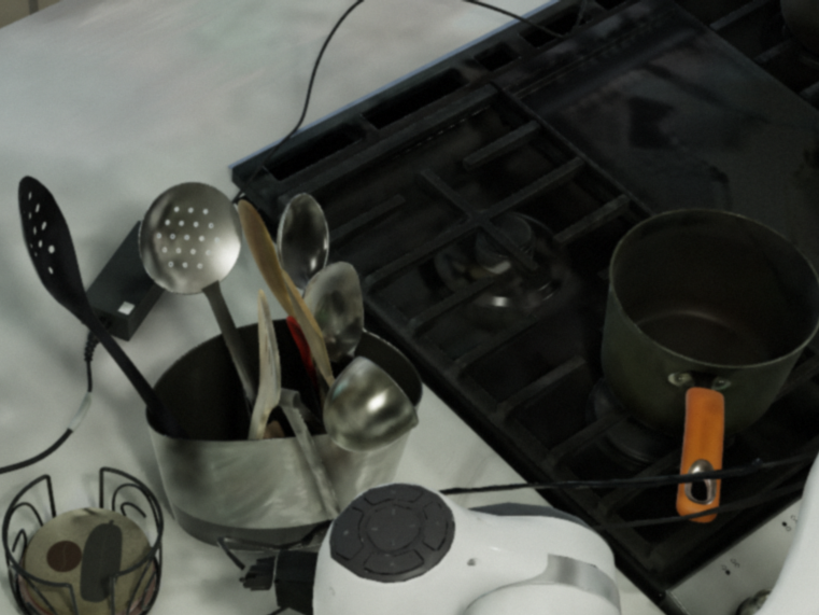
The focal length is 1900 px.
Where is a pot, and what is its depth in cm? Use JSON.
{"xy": [672, 322], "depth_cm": 163.8}
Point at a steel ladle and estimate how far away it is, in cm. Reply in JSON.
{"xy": [358, 391], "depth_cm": 128.7}
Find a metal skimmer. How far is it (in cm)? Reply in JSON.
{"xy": [219, 255], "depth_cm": 144.3}
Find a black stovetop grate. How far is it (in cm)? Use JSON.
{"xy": [398, 321], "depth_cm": 164.6}
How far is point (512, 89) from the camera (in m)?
1.827
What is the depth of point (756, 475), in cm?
160.3
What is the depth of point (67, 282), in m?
1.372
